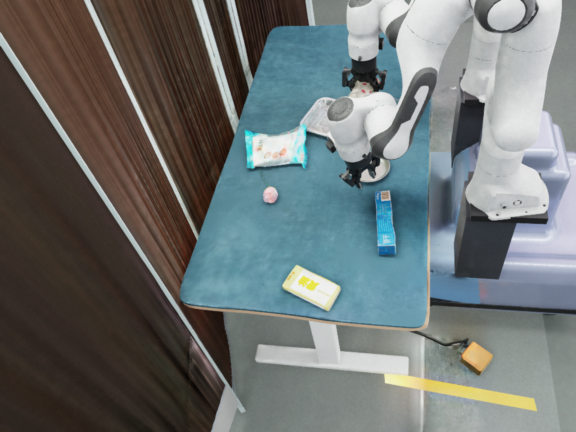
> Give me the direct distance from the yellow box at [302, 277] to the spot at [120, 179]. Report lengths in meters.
Just about 0.56m.
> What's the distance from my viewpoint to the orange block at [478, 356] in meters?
Around 1.96m.
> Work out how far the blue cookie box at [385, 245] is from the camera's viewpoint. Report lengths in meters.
1.44m from the camera.
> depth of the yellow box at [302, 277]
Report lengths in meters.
Its depth is about 1.45m.
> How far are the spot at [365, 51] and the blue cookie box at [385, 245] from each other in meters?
About 0.56m, straight-line.
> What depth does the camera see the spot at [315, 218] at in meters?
1.60m.
